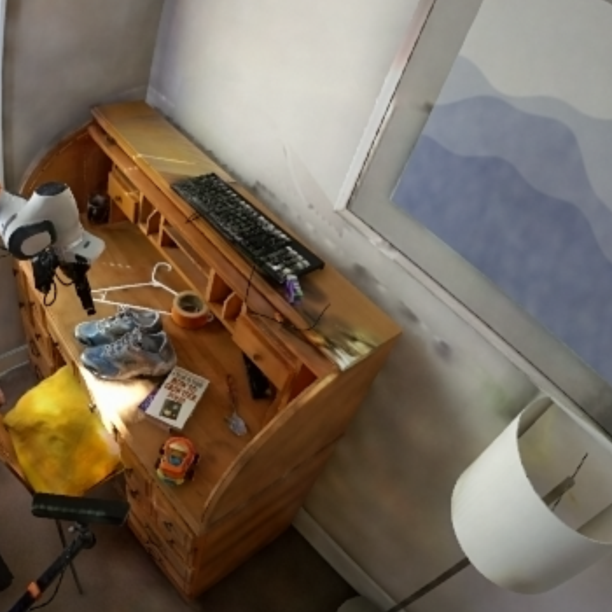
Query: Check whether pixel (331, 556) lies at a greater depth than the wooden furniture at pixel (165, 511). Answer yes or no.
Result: yes
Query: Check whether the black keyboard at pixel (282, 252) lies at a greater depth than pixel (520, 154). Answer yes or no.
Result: yes
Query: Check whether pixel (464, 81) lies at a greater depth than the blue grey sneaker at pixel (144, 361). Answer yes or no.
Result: no
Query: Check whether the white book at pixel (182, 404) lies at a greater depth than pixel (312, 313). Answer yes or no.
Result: yes
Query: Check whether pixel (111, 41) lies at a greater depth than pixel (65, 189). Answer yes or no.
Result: yes
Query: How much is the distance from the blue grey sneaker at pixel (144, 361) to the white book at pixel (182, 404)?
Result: 15.7 centimeters
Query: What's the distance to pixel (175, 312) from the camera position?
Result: 151.9 centimeters
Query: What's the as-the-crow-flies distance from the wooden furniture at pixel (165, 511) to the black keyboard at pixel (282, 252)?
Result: 70.4 centimeters
